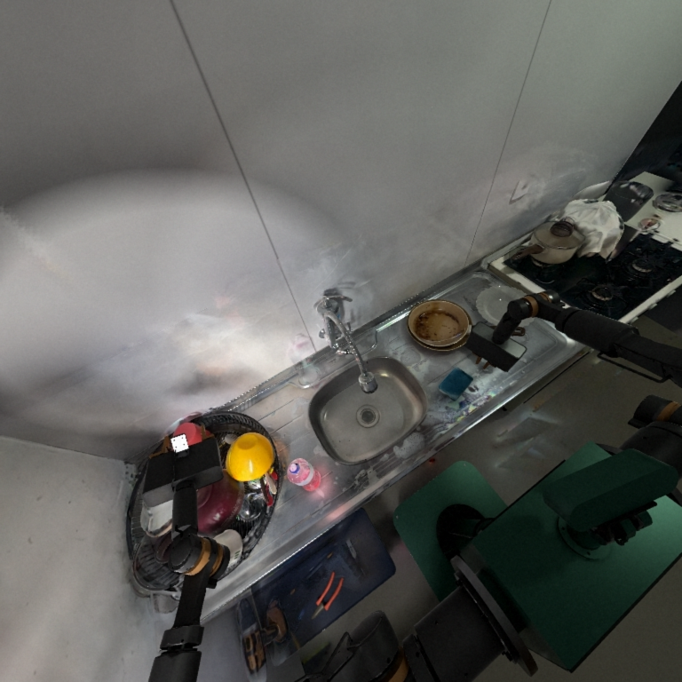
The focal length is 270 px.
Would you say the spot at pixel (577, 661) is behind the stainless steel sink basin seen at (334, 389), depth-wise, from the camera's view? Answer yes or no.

no

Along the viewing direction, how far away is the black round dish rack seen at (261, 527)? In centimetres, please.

79.4 cm

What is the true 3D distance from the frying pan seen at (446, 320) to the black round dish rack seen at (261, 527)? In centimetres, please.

97.0 cm

